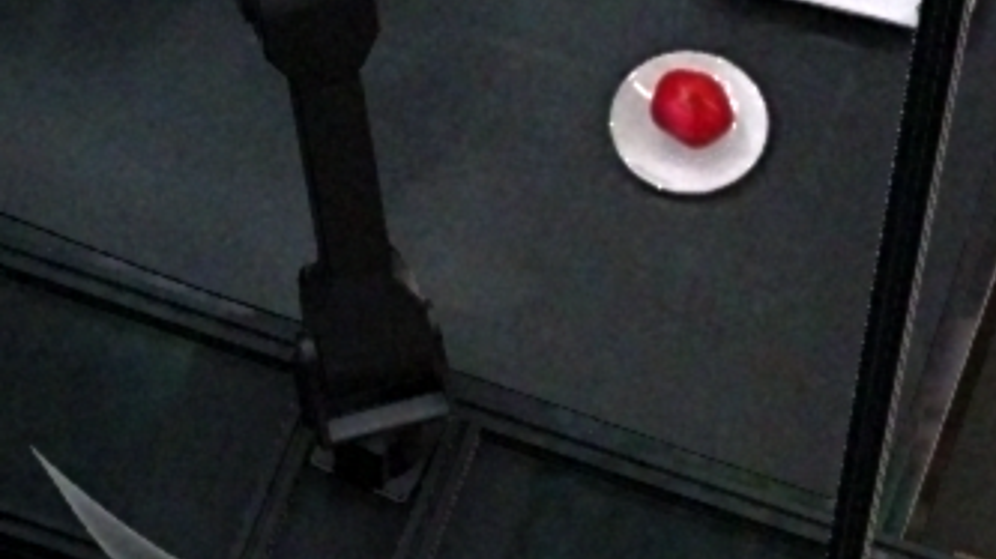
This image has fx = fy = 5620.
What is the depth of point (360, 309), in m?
3.325
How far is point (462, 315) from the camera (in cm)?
349.9
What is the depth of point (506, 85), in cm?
357.0
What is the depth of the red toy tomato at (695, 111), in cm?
354.6
